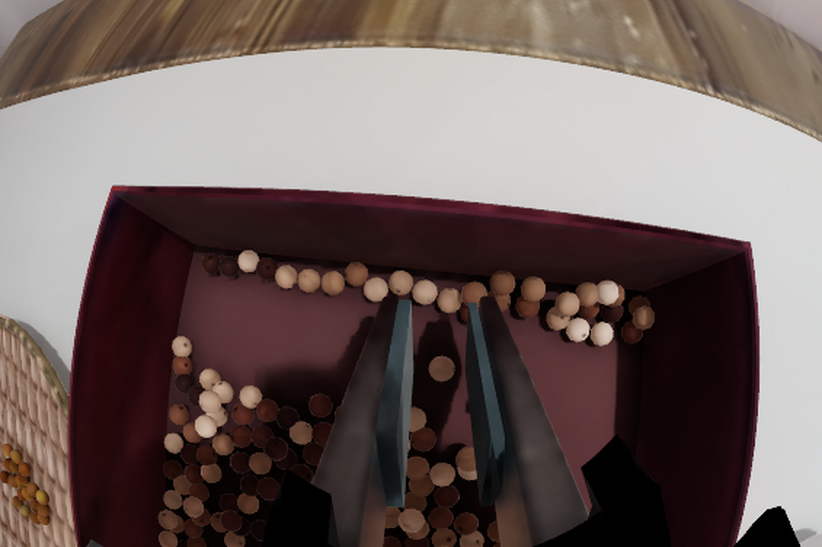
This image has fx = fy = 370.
Prompt: I need to center on point (x=722, y=150). Shift left or right?
Response: Right.

Prompt: How far to the left or right of where the gripper is pointing is point (x=104, y=198)? I need it in centimeters.
Response: Left: 16.6 centimeters.

Prompt: What is the two-direction offset between the gripper axis and point (x=328, y=266)? I need it in centimeters.
Response: Left: 3.7 centimeters, up: 0.4 centimeters.

Prompt: how far forward along the tool axis is point (x=328, y=266) relative to the finger tips
I need it in centimeters.
Response: Approximately 3.5 centimeters.

Prompt: Forward gap along the tool axis between gripper tips and point (x=104, y=198)? I need it in centimeters.
Response: Approximately 5.4 centimeters.

